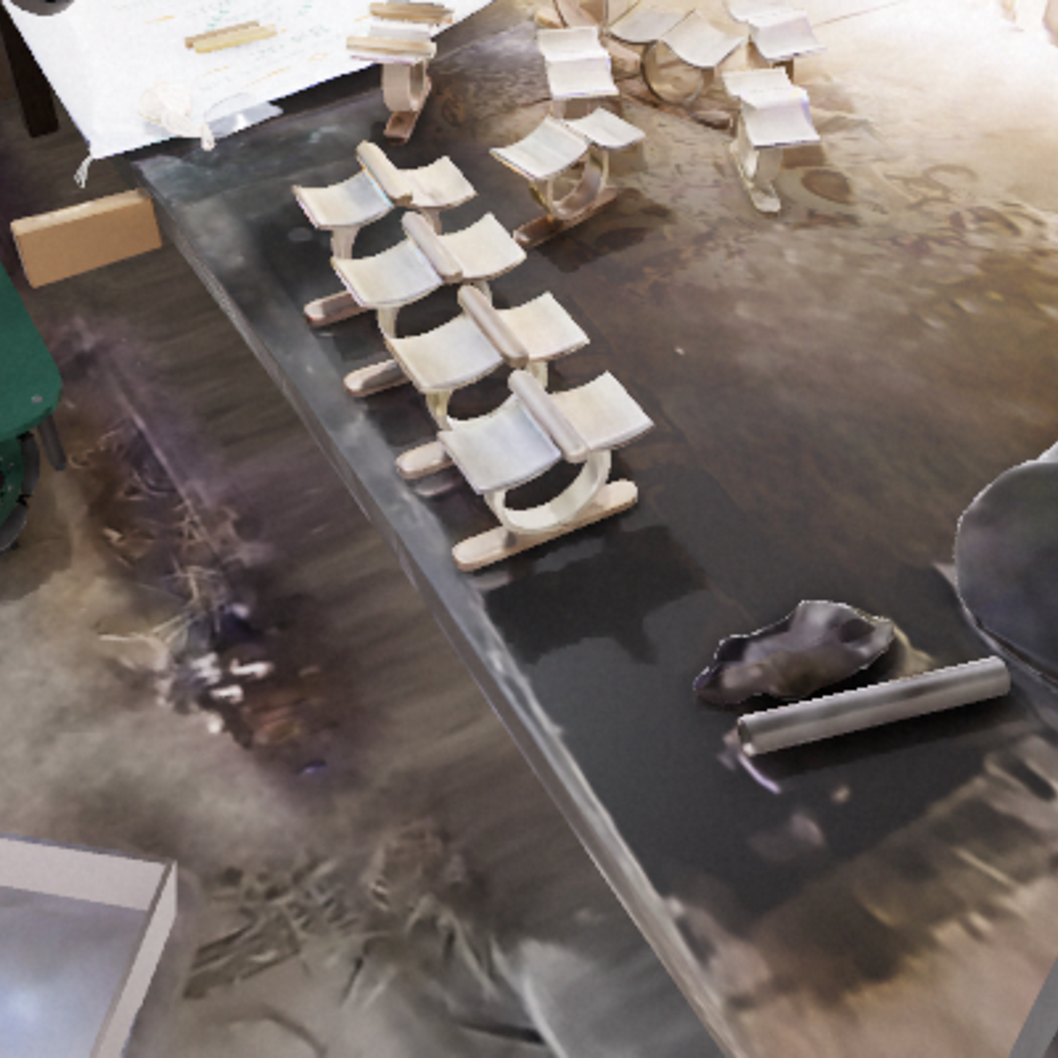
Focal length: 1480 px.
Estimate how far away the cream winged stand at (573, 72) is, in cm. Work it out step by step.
True size ≈ 5.3 cm
Edges: (548, 77), (610, 65)
Size in pixels = √((610 − 548)² + (77 − 65)²) = 63 px
Distance from the camera = focal length × true size ÷ size in pixels = 1480 × 5.3 ÷ 63 = 124.5 cm
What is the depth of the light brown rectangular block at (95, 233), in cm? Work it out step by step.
True size ≈ 11.9 cm
Edges: (18, 256), (155, 216)
Size in pixels = √((155 − 18)² + (256 − 216)²) = 143 px
Distance from the camera = focal length × true size ÷ size in pixels = 1480 × 11.9 ÷ 143 = 123.2 cm
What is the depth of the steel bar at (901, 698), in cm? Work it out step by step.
True size ≈ 15.4 cm
Edges: (739, 737), (1007, 673)
Size in pixels = √((1007 − 739)² + (737 − 673)²) = 276 px
Distance from the camera = focal length × true size ÷ size in pixels = 1480 × 15.4 ÷ 276 = 82.6 cm
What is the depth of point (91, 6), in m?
1.419
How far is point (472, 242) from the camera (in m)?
1.030
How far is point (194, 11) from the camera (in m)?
1.437
